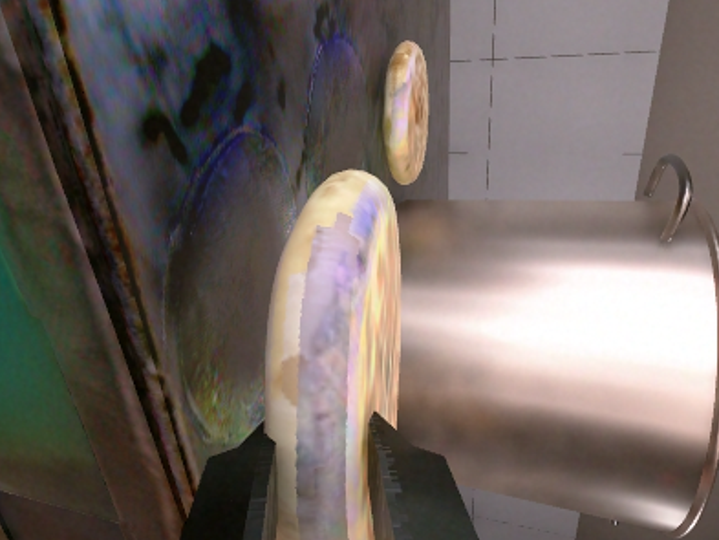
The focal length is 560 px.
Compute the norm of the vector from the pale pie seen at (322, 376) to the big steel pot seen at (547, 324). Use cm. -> 35
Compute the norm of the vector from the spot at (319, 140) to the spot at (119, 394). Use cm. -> 19
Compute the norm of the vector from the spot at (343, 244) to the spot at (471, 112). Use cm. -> 183
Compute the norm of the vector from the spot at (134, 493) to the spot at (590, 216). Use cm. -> 40
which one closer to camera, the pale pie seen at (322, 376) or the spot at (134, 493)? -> pale pie seen at (322, 376)
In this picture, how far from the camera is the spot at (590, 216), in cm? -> 47
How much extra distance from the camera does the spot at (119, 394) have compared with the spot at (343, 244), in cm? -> 8
